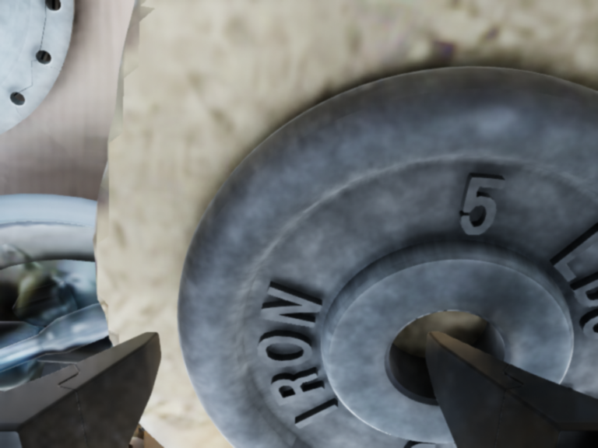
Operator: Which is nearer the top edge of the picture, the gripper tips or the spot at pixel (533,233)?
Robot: The spot at pixel (533,233)
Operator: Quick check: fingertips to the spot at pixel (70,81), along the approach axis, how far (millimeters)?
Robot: 243 mm
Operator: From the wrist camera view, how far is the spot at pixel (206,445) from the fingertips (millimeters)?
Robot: 76 mm
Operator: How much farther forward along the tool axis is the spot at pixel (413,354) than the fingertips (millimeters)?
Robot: 12 mm
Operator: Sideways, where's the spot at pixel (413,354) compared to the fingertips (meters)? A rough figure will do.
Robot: 0.04 m right
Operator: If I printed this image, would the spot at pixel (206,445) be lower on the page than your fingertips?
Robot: Yes
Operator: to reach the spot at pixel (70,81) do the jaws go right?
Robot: No
